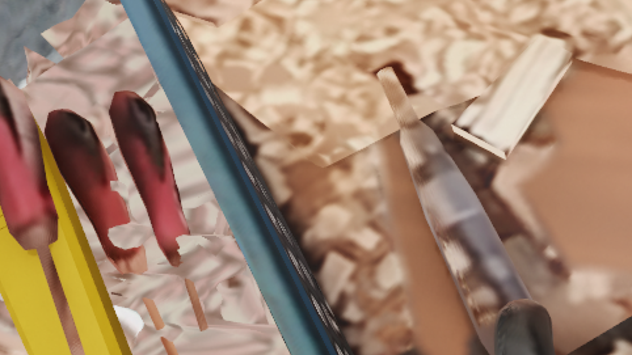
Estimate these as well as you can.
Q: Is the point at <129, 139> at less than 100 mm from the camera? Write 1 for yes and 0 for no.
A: 0
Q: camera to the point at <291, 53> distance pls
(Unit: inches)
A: Approximately 13.2 in.
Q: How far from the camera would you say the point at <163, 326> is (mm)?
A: Looks like 259 mm.
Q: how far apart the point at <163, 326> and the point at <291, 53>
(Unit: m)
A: That's roughly 0.123 m.
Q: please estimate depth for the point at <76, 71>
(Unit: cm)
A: It's 29.2 cm away.
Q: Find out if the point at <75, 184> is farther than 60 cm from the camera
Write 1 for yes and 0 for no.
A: 0
